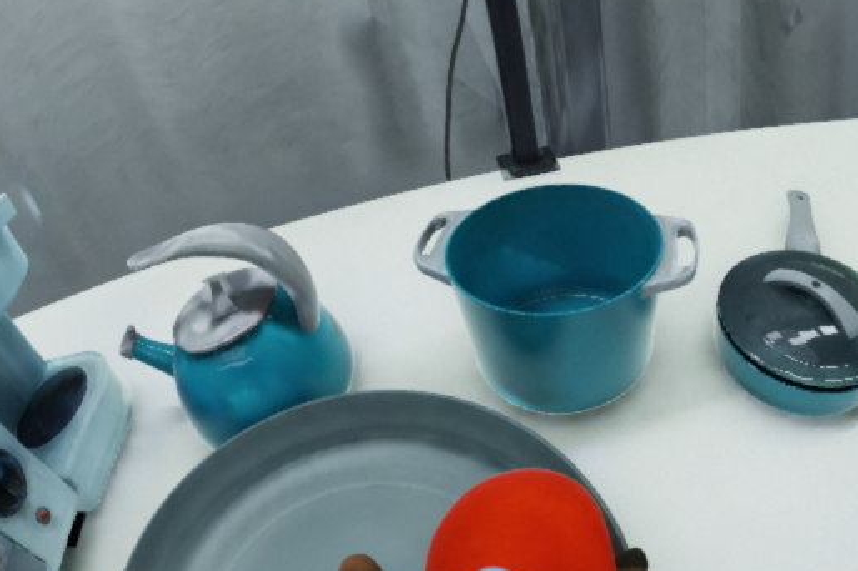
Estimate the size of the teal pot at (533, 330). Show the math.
Actual size ≈ 14.0 cm
Edge pixels: (426, 225), (652, 338)
Size in pixels = √((652 − 426)² + (338 − 225)²) = 253 px
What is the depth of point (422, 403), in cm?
26.9
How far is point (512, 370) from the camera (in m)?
0.269
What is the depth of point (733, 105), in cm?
96.1
